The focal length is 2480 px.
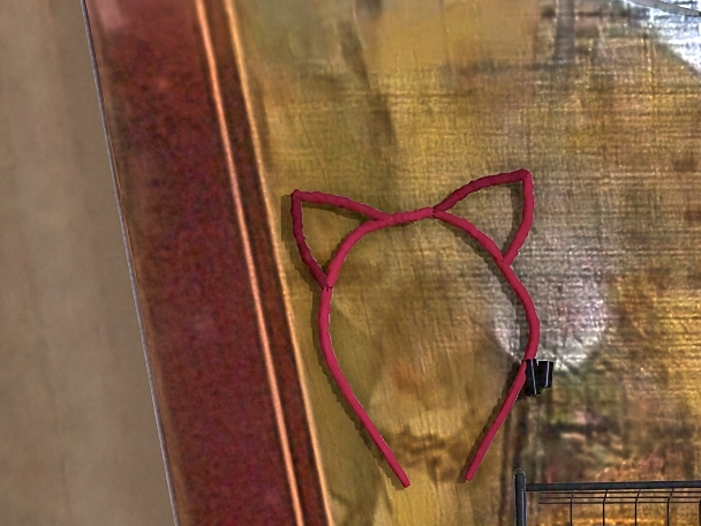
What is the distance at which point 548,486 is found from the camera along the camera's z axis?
0.980 metres

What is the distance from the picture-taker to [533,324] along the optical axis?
1398mm

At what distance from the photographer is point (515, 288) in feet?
4.609

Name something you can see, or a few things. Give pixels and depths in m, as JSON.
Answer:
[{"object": "black wire rack", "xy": [520, 524], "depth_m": 0.934}]

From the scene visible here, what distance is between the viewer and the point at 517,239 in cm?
141.1

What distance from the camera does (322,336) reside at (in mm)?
1404

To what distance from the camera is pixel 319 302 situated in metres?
1.410

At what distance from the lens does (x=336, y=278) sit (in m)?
1.413
